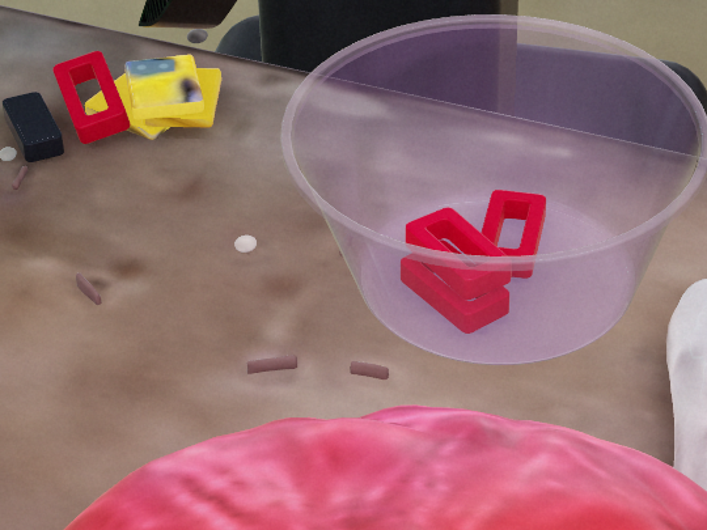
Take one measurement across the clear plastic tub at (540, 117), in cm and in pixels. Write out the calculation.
Physical size ≈ 16.0 cm
Opposite edges: (315, 69), (646, 270)
Apparent size = √((646 − 315)² + (270 − 69)²) = 387 px
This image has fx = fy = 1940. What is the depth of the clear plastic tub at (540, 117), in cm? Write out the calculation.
Depth = focal length × physical size ÷ apparent size = 1940 × 16.0 ÷ 387 = 80.2 cm
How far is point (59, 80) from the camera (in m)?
0.889
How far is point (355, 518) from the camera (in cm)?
52.3
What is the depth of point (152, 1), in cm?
76.5
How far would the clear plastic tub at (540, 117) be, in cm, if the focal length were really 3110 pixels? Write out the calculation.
Depth = focal length × physical size ÷ apparent size = 3110 × 16.0 ÷ 387 = 128.6 cm
